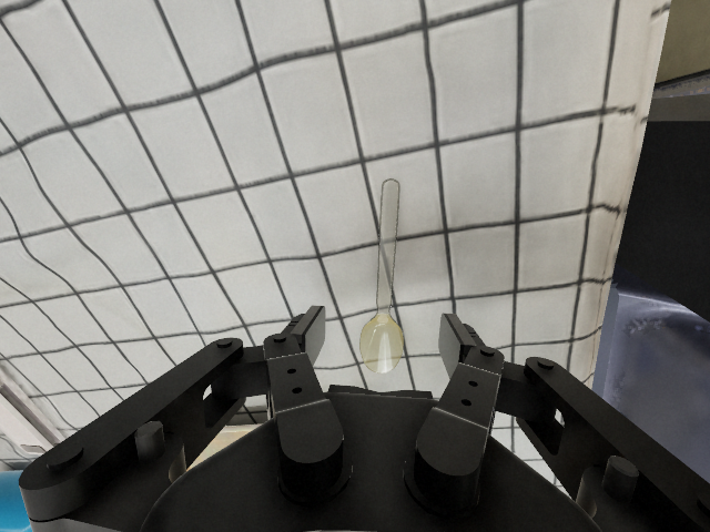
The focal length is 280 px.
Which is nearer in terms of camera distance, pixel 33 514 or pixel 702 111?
pixel 33 514

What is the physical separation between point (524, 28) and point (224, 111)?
0.140 m

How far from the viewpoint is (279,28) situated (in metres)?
0.119

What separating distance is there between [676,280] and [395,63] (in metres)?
0.290

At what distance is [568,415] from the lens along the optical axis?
74 millimetres

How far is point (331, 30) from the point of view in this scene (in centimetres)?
11.9

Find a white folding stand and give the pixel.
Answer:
(1, 398)

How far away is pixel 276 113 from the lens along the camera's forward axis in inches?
5.30

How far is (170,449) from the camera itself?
7.1 cm

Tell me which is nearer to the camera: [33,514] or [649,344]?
[33,514]

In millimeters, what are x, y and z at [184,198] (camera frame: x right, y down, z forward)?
(-95, -38, 166)

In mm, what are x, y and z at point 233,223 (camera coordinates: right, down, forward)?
(-72, -25, 173)

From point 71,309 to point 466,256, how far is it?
0.287 m

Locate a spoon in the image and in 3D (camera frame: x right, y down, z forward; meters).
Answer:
(377, 347), at (0.018, 0.058, 0.196)

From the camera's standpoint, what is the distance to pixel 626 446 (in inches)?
2.37

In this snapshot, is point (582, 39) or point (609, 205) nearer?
point (582, 39)

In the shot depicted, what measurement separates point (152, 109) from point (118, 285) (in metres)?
0.128

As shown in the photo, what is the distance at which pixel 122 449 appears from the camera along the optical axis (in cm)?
6.4

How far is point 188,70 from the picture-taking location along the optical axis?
0.456 feet
